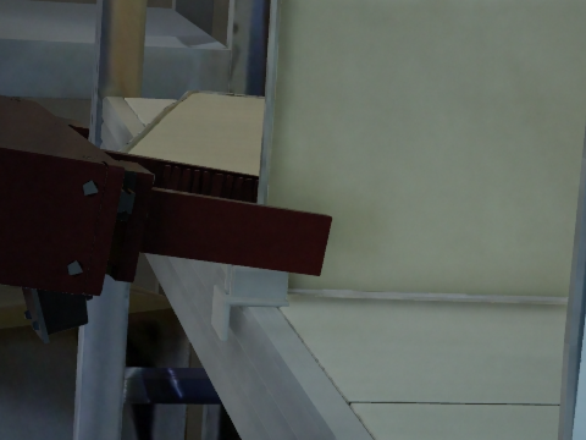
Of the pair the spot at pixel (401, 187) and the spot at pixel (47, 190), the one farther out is the spot at pixel (401, 187).
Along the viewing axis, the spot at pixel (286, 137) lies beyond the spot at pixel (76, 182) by 11 centimeters.
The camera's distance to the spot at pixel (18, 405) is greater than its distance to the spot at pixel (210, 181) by 86 centimeters.
